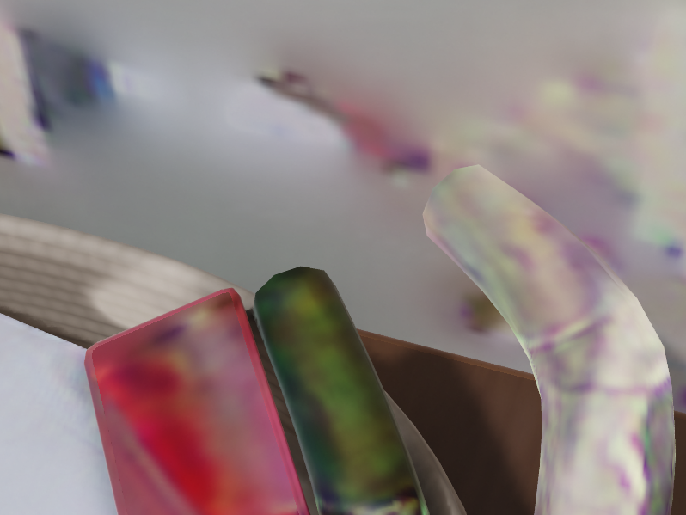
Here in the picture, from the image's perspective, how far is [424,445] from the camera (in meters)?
0.274

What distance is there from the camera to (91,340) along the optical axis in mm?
355

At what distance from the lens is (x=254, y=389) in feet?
0.849

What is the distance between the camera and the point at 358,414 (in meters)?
0.245

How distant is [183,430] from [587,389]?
0.090 meters

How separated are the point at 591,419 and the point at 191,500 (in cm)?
8.7

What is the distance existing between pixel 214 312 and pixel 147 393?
0.088ft

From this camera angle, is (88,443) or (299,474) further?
(299,474)

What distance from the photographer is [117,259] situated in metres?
0.314

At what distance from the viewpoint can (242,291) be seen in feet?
1.002

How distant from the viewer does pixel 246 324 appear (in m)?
0.271

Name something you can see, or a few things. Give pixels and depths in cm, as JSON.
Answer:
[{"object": "red elongated slab", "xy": [167, 419], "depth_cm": 25.5}]

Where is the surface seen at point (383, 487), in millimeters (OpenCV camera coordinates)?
(8, 48, 233)

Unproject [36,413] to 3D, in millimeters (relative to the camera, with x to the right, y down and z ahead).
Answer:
(-75, 38, 271)

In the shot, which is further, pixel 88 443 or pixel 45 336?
pixel 45 336

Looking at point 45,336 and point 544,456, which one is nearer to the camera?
point 544,456

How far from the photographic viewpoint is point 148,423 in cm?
25.5

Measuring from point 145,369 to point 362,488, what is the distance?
0.208ft
